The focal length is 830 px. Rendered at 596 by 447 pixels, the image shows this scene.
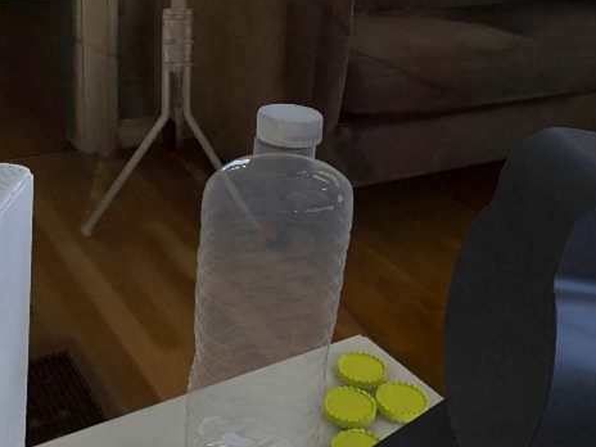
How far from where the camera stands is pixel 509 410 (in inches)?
6.49

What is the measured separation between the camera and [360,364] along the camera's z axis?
0.534 metres

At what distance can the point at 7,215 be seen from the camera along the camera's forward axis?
0.245 m

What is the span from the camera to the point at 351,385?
519 millimetres

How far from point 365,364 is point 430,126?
162.1 cm

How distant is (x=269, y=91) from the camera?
1861mm

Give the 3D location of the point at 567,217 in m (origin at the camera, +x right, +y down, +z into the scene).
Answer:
(0.049, -0.001, 0.151)

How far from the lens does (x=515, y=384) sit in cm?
16.3

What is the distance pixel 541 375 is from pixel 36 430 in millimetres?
1353

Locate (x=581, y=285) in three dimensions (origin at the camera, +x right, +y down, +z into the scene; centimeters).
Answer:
(5.2, 1.1, 15.3)

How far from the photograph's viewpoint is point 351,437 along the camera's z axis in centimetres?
47.1

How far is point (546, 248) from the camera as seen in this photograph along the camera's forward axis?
156 mm

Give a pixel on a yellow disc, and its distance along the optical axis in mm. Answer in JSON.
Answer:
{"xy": [397, 401], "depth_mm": 502}

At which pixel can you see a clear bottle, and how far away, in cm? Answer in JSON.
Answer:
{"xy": [247, 446], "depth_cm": 41.3}
